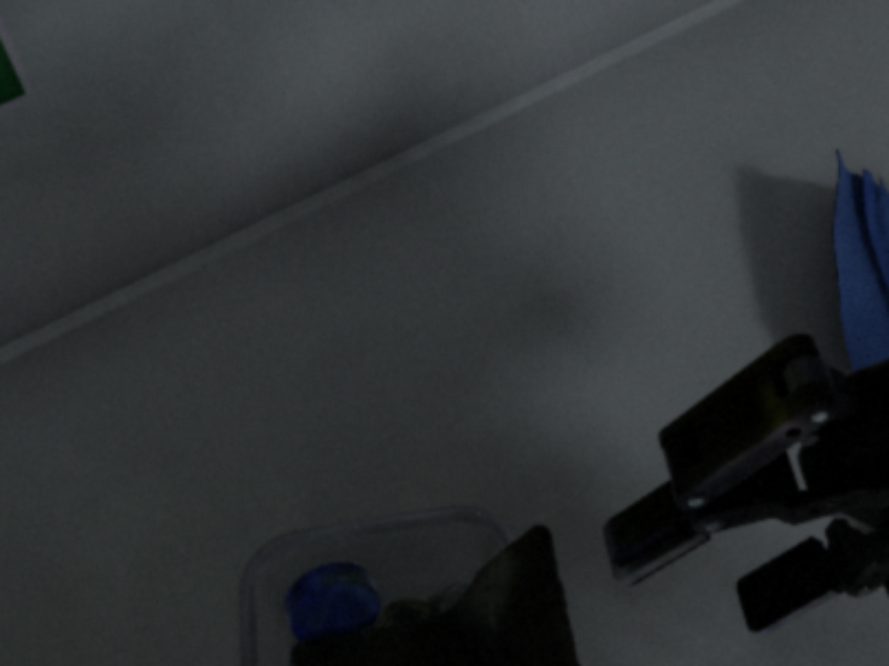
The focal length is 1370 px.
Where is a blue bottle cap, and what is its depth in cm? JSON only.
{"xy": [317, 609], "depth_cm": 57.6}
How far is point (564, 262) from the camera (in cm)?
72.8
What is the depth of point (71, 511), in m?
0.652
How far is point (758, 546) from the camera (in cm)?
61.7
